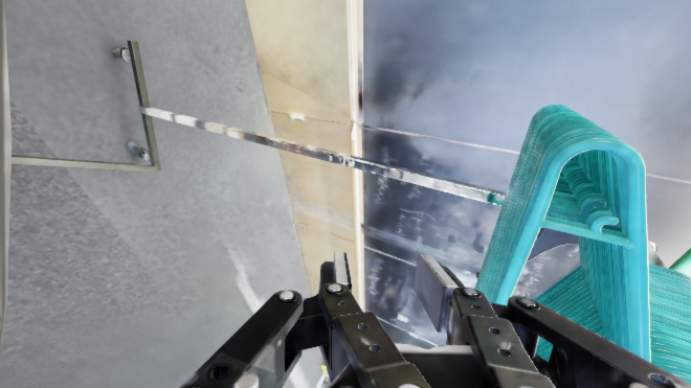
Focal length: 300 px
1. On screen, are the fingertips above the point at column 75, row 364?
yes
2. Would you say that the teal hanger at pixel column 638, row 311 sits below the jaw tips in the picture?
yes
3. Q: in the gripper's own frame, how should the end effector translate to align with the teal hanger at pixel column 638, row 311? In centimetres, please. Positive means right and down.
(+18.2, +4.5)
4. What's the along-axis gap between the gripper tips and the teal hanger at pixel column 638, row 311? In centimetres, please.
2.6
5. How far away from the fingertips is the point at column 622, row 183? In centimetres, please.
16.7
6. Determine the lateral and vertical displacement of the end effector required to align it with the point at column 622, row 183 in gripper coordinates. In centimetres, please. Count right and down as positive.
(+15.8, -4.2)
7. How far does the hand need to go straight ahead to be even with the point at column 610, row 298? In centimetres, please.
8.9
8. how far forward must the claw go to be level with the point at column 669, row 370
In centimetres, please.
5.4
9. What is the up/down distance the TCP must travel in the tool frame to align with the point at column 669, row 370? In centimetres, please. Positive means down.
+11.9
